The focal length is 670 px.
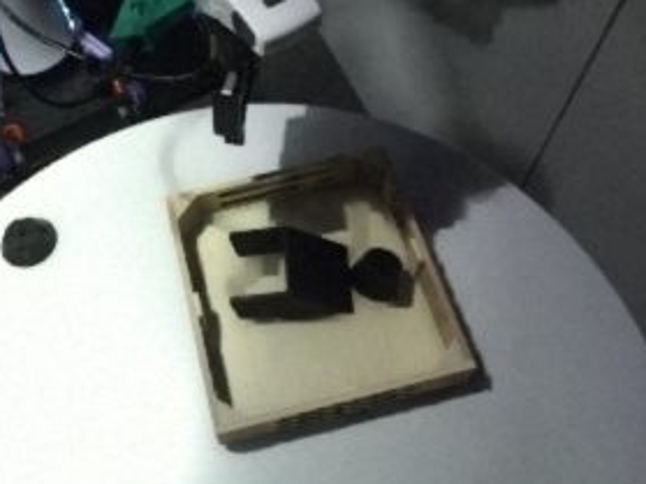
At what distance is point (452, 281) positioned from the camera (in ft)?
2.716

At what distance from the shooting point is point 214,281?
2.670ft

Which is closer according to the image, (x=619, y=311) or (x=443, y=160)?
(x=619, y=311)

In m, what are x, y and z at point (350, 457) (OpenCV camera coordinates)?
(0.024, 0.229, 0.725)

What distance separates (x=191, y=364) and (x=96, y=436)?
0.427 feet

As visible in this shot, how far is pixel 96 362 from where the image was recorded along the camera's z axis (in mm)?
762

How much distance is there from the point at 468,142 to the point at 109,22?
2.999ft

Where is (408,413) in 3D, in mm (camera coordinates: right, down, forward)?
(88, 186, 750)

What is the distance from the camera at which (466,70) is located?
159.6 centimetres

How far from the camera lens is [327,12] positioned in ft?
7.619

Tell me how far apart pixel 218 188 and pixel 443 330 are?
0.312 metres

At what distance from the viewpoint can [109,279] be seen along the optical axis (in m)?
0.813

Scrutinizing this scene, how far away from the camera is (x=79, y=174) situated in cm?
88.4

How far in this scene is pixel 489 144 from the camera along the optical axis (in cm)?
162.1

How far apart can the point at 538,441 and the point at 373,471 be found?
17.7 centimetres
